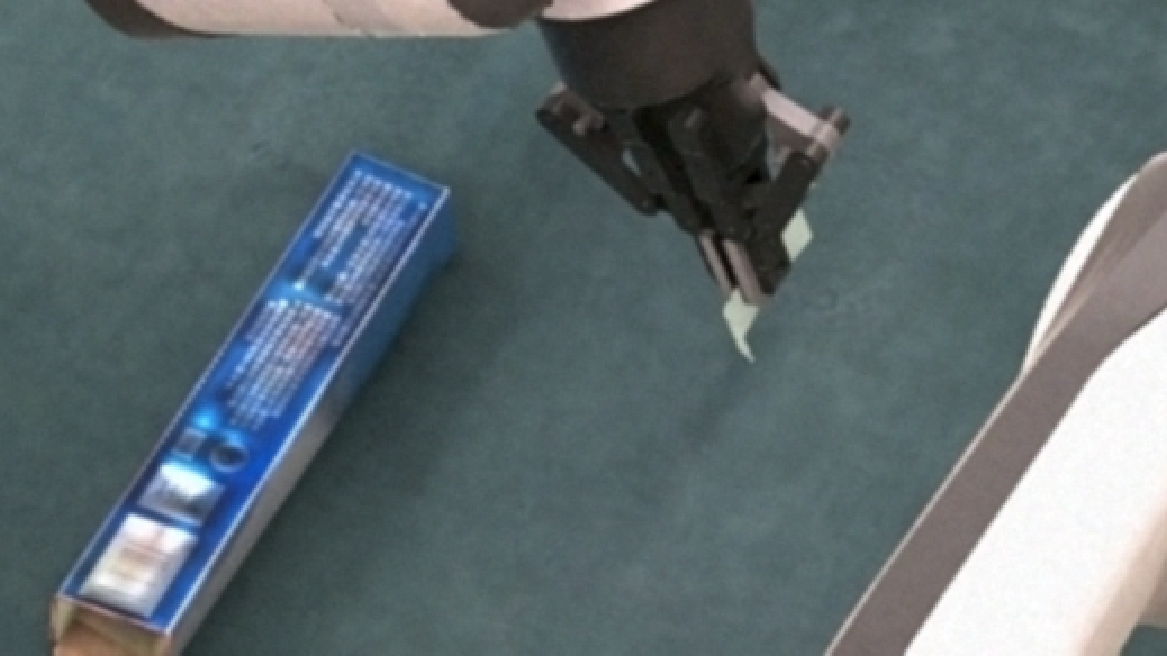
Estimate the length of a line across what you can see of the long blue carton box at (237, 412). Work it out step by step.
Actual span: about 5.5 cm
Edge pixels: (195, 384), (309, 460)
Span in pixels = sqrt((309 - 195)^2 + (460 - 384)^2) = 137 px
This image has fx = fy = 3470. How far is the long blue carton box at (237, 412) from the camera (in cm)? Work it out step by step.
Depth = focal length * actual span / span in pixels = 3470 * 5.5 / 137 = 139.3 cm
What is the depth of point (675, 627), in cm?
129.8
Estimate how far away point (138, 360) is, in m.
1.397
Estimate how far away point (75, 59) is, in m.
1.508
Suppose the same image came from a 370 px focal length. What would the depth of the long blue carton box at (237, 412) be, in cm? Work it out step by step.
Depth = focal length * actual span / span in pixels = 370 * 5.5 / 137 = 14.9 cm
